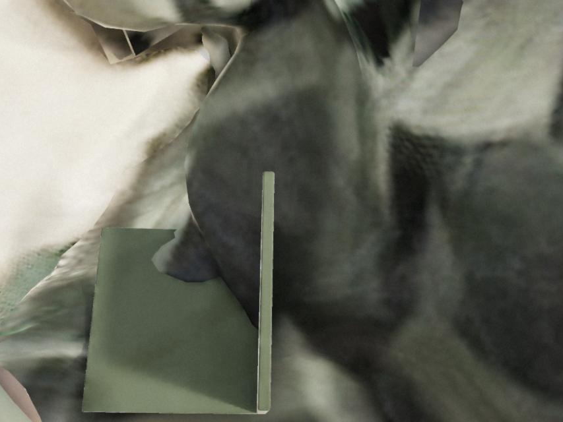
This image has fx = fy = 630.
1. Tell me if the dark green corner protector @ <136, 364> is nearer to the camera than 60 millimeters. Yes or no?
no
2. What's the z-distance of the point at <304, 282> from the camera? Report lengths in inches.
5.7
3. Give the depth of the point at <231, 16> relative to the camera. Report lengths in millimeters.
158
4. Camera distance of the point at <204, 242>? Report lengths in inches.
6.2
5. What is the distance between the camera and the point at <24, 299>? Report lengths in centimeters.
16.8
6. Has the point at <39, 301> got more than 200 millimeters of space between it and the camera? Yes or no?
no
